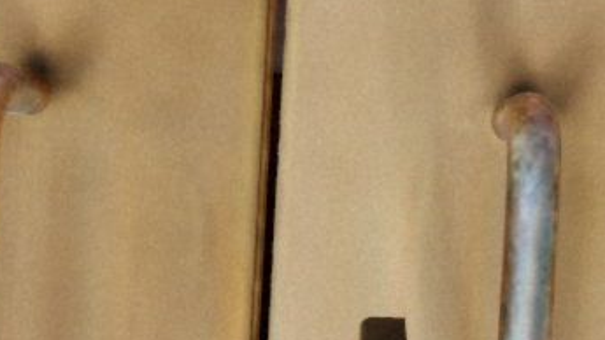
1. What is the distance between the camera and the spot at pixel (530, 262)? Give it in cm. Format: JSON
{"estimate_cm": 19}
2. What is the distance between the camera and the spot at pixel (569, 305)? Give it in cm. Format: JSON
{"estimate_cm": 22}
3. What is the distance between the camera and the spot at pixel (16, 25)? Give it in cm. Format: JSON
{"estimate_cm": 23}
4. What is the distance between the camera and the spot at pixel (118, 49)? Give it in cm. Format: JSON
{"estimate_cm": 23}
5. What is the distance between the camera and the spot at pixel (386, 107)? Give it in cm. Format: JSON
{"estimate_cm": 23}
